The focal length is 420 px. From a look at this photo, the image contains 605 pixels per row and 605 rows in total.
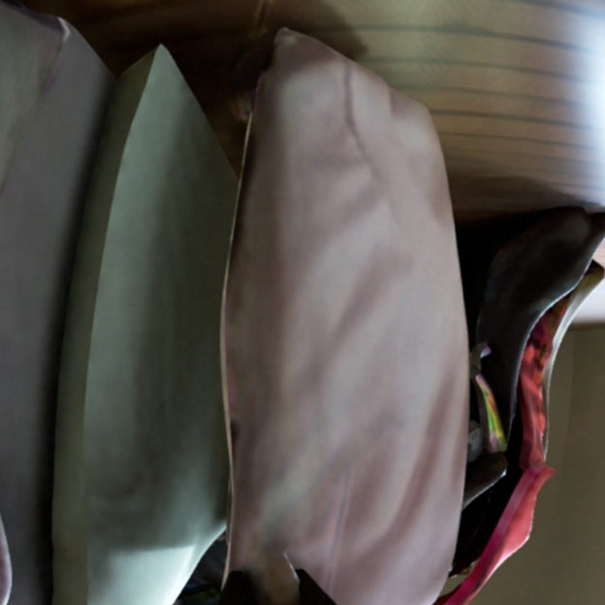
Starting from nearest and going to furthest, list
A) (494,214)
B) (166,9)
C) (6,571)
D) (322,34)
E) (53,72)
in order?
(6,571)
(53,72)
(166,9)
(322,34)
(494,214)

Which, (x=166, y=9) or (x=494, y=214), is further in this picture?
(x=494, y=214)

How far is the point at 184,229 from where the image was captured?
146mm

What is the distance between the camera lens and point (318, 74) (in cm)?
13.5

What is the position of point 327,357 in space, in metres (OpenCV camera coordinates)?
(0.007, 0.015, 0.116)

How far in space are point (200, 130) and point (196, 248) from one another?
0.048 m

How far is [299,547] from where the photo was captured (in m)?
0.097

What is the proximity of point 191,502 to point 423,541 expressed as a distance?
0.093 meters

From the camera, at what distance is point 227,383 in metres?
0.109

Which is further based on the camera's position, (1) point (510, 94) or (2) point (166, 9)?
(1) point (510, 94)

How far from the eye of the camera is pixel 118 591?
3.84 inches

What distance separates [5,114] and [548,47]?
0.728 ft

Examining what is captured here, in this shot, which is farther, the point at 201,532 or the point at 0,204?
the point at 201,532

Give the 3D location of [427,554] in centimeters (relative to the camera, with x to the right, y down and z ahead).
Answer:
(4.6, 8.5, 12.3)

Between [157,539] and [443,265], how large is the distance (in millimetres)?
141

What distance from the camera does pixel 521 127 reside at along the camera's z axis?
232mm

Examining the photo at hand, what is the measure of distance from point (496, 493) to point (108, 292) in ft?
1.820

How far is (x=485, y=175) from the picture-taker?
313 millimetres

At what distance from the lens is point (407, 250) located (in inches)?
5.62

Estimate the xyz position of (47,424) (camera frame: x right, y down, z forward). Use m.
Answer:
(-0.071, 0.036, 0.101)

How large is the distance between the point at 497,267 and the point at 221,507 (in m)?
0.332

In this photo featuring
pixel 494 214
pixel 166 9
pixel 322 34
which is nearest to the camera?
pixel 166 9

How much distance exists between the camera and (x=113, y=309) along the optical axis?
10.6cm
